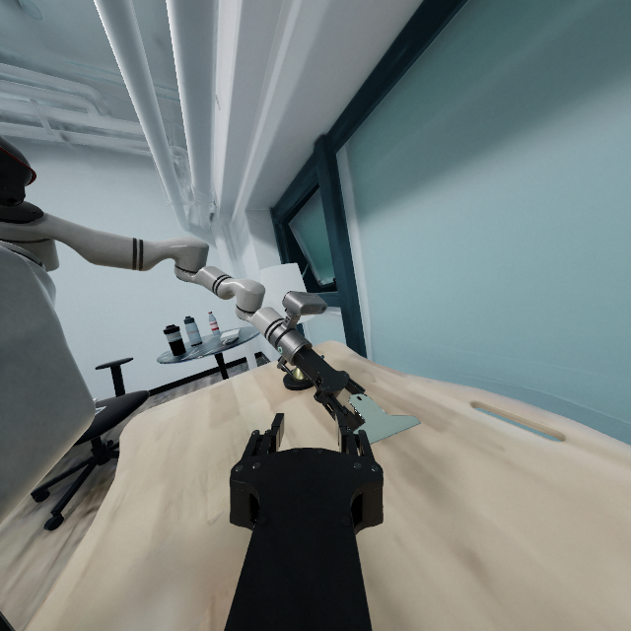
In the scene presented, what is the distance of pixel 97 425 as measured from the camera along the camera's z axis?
121.3 cm

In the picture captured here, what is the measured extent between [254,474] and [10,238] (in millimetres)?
524

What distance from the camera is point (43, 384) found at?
0.207 meters

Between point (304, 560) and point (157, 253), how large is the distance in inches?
21.54

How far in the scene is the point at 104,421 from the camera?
1.244 meters

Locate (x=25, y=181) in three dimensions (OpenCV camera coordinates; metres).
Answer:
(-0.315, -0.145, 0.207)

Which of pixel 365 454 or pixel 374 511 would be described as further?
pixel 365 454

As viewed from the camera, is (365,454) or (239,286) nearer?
(365,454)

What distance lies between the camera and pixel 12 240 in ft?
0.982

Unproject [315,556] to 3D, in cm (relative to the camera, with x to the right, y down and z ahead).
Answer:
(0.0, 9.0, 7.1)

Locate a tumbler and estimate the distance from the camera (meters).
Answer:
[176, 343], 1.386 meters

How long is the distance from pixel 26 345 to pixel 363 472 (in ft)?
1.147

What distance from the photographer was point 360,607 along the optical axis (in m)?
0.059

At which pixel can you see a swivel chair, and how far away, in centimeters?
(122, 410), 134.6 centimeters

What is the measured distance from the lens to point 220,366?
1666 millimetres

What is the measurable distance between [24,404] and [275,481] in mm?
269

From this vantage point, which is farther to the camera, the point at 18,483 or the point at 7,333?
the point at 7,333

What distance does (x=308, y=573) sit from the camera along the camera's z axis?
66 millimetres

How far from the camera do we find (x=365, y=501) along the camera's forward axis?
0.102 meters
